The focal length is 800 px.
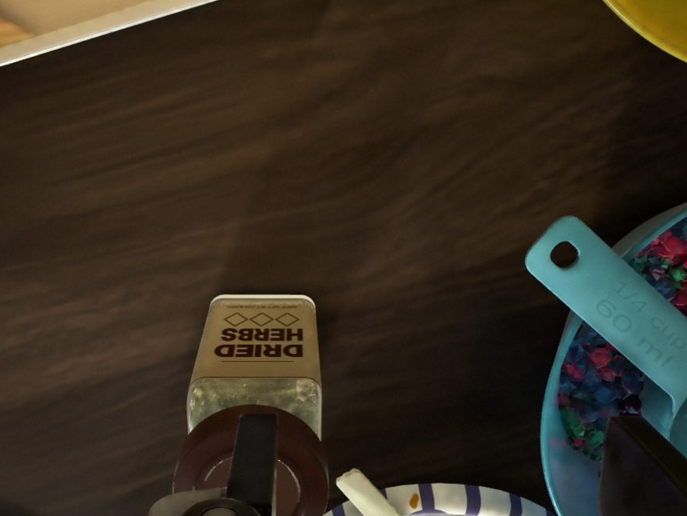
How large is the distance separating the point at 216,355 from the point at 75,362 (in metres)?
0.09

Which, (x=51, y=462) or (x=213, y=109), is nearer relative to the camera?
(x=213, y=109)

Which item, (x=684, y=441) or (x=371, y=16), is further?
(x=684, y=441)

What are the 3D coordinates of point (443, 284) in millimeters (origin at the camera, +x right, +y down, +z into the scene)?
(41, 11, 327)

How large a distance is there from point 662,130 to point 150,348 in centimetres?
22.0

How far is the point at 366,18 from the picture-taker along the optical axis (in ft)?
0.96

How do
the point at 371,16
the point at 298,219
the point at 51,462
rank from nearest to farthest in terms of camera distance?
1. the point at 371,16
2. the point at 298,219
3. the point at 51,462

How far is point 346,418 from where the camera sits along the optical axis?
34.4cm

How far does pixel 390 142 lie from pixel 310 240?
49 millimetres

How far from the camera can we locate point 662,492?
13.7cm

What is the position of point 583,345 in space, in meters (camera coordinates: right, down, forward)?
(0.090, 0.033, 0.302)

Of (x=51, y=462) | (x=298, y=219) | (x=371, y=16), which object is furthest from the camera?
(x=51, y=462)

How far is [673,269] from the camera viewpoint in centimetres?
29.1

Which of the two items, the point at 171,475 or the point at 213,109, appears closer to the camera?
the point at 213,109

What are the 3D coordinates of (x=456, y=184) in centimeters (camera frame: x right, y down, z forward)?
(4.4, -2.9, 31.4)

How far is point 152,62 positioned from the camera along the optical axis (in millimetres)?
292

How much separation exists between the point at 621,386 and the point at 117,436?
0.672ft

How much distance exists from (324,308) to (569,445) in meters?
0.11

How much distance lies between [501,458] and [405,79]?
17.1 cm

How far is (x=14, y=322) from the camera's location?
1.050ft

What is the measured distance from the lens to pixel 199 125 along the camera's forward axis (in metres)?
0.30

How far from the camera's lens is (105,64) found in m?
0.29

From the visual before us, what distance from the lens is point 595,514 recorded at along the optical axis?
1.008 feet
